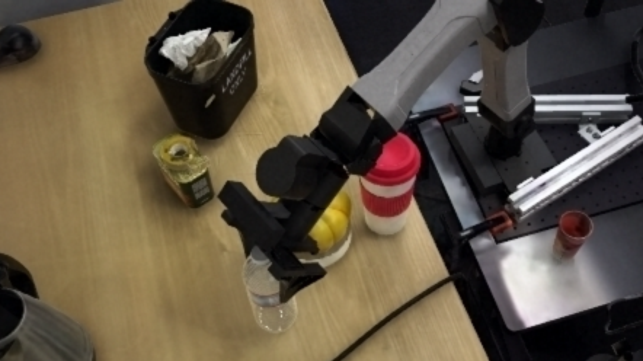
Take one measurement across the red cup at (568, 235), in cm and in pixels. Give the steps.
True size ≈ 4.6 cm
Edge pixels: (557, 229), (583, 243)
Size in the image = √((583 - 557)² + (243 - 229)²) = 30 px
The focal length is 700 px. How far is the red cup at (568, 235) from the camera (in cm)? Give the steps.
Depth = focal length × true size / size in the image = 700 × 4.6 / 30 = 107.3 cm
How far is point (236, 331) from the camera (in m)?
1.050
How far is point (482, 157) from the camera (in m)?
1.212
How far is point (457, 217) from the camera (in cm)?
120.6
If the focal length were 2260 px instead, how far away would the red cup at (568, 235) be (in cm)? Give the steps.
Depth = focal length × true size / size in the image = 2260 × 4.6 / 30 = 346.5 cm
